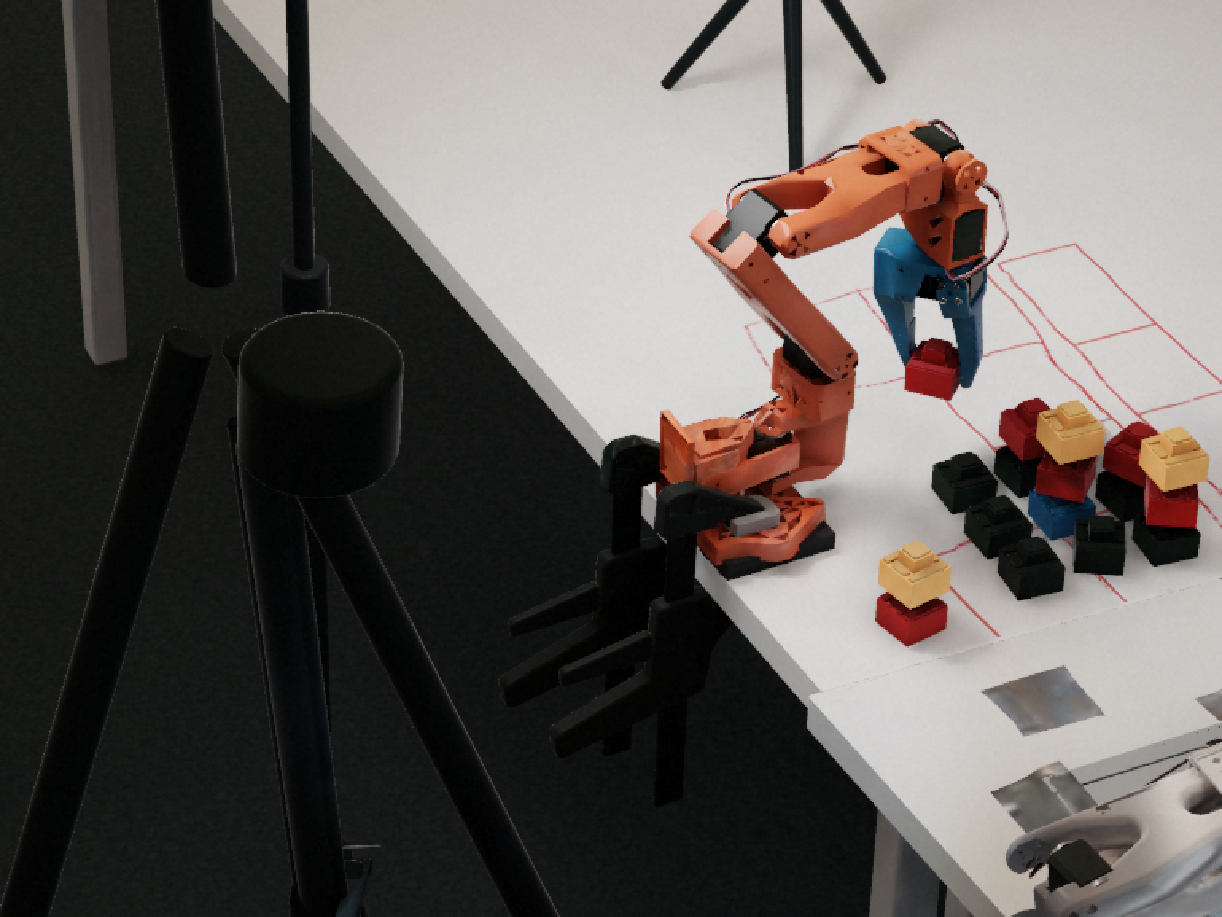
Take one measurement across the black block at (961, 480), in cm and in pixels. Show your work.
Physical span ≈ 3.8 cm
Endpoints: (936, 494), (987, 468)
Apparent span = sqrt((987 - 936)^2 + (494 - 468)^2) = 57 px
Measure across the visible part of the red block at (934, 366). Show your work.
Physical span ≈ 3.8 cm
Endpoints: (927, 396), (941, 339)
Apparent span = sqrt((941 - 927)^2 + (396 - 339)^2) = 59 px
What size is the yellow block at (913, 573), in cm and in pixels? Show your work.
Physical span ≈ 4.2 cm
Endpoints: (883, 588), (944, 560)
Apparent span = sqrt((944 - 883)^2 + (588 - 560)^2) = 67 px
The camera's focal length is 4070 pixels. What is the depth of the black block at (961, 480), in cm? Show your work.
Depth = focal length * physical span / apparent span = 4070 * 3.8 / 57 = 271.3 cm
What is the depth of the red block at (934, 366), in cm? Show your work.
Depth = focal length * physical span / apparent span = 4070 * 3.8 / 59 = 262.1 cm
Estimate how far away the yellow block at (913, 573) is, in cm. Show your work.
Depth = focal length * physical span / apparent span = 4070 * 4.2 / 67 = 255.1 cm
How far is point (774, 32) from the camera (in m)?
3.159
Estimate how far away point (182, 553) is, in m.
3.836
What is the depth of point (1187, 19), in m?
3.188
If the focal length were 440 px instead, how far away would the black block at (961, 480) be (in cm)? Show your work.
Depth = focal length * physical span / apparent span = 440 * 3.8 / 57 = 29.3 cm
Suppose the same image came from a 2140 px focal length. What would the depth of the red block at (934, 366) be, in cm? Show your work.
Depth = focal length * physical span / apparent span = 2140 * 3.8 / 59 = 137.8 cm
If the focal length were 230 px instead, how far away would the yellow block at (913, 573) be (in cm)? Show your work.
Depth = focal length * physical span / apparent span = 230 * 4.2 / 67 = 14.4 cm
